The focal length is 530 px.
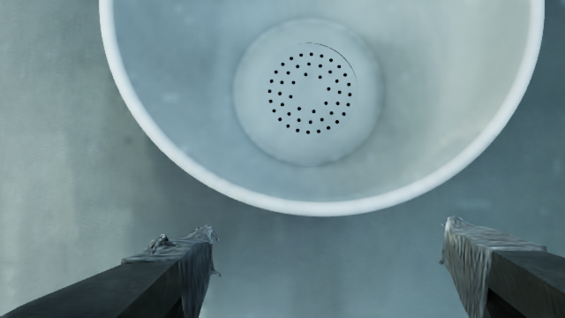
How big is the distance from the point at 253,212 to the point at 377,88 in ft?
0.27

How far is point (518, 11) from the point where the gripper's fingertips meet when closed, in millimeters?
85

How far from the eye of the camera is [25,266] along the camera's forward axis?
0.25 meters

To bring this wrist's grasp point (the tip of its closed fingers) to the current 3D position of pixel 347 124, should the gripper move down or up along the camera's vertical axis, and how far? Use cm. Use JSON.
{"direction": "up", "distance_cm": 3.8}

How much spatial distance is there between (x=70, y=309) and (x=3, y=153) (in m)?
0.20

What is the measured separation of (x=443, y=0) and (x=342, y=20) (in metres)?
0.06

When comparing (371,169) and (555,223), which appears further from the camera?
(555,223)

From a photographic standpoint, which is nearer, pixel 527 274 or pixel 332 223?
pixel 527 274

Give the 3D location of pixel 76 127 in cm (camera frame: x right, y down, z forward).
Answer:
(-10.0, -1.5, 25.8)

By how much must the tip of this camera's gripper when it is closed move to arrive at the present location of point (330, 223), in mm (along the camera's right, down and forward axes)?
(10, 8, 100)

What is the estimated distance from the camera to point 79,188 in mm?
254

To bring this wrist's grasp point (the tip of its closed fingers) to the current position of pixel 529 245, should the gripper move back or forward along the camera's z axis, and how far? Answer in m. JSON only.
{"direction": "back", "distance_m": 0.032}

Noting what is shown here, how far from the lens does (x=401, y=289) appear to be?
244 mm

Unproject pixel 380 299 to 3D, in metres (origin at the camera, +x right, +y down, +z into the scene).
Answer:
(0.045, 0.064, 0.244)

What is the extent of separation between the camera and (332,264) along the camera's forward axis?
0.809 feet

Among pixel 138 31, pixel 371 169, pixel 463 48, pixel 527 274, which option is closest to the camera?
pixel 527 274

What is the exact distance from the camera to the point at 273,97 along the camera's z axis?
25.2 centimetres

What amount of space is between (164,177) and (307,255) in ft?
0.25

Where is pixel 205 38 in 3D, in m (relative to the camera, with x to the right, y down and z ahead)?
(-0.034, -0.052, 0.231)

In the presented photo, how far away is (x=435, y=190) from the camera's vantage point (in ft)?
0.82

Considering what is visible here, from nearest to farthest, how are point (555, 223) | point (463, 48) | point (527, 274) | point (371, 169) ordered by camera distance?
point (527, 274) < point (463, 48) < point (371, 169) < point (555, 223)

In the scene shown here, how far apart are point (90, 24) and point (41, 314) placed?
0.681 feet

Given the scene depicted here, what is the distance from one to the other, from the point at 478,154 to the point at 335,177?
0.312 feet

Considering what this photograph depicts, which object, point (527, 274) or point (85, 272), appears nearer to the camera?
point (527, 274)

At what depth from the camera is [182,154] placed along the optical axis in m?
0.14

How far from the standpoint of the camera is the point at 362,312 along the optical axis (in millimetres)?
243

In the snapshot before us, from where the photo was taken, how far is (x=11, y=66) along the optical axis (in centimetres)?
26.3
